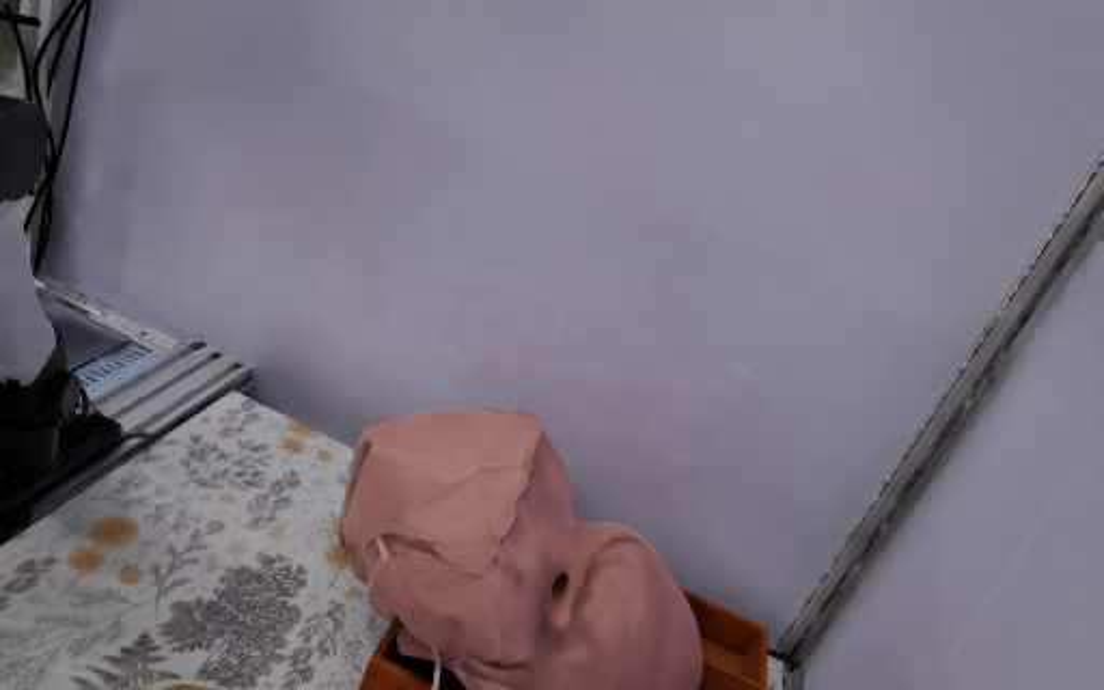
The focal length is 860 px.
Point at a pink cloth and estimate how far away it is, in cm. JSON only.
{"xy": [443, 518], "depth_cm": 63.2}
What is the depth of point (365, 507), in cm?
66.8
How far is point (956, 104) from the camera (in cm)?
75.5
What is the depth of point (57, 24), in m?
0.93
